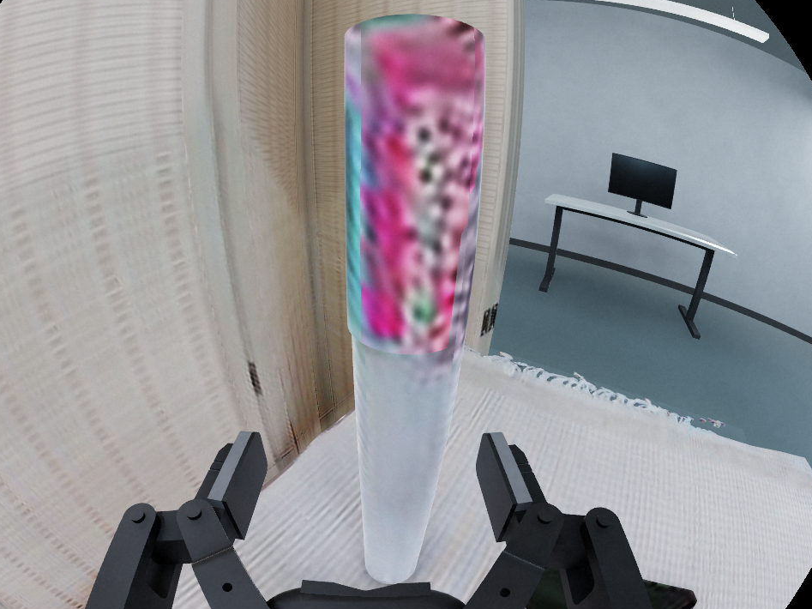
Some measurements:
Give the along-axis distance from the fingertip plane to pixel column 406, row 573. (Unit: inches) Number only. 0.6
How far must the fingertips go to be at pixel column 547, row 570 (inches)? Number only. 8.5
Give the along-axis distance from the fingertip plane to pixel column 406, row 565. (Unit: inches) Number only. 0.5
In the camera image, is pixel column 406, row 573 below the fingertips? yes
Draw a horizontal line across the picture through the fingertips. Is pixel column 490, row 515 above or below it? below
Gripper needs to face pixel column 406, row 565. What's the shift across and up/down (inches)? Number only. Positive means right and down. +0.9, +5.1
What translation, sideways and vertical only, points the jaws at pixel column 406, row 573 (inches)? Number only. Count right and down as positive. +0.9, +5.8
